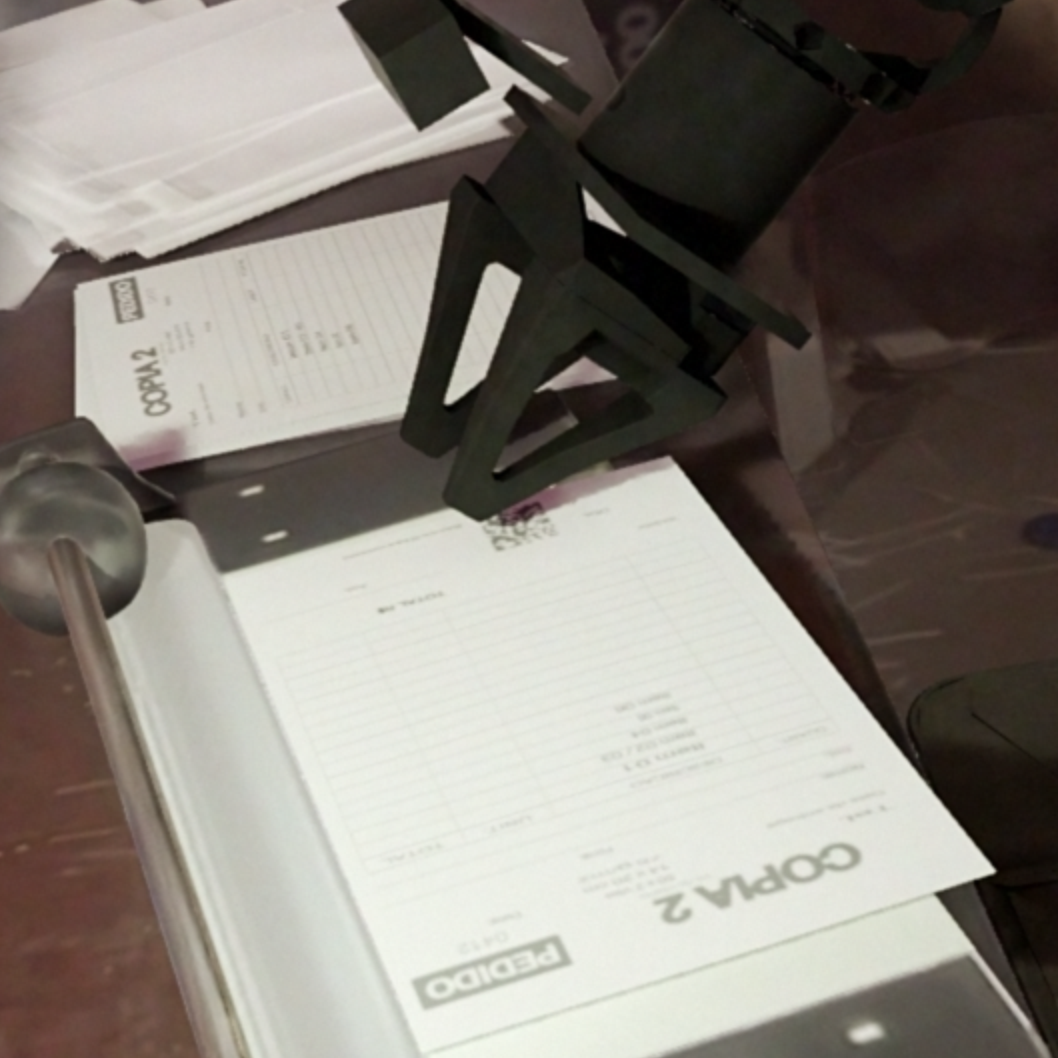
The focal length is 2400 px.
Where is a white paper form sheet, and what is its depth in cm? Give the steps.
Pixel: (593, 703)
Endpoints: (322, 819), (823, 658)
Size in pixels = sqrt((823 - 322)^2 + (819 - 658)^2) = 526 px
True size: about 13.7 cm
Distance from the camera = focal length * true size / size in pixels = 2400 * 13.7 / 526 = 62.5 cm
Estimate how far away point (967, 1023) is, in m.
0.512
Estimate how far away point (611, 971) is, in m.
0.538
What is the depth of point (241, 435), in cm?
80.2
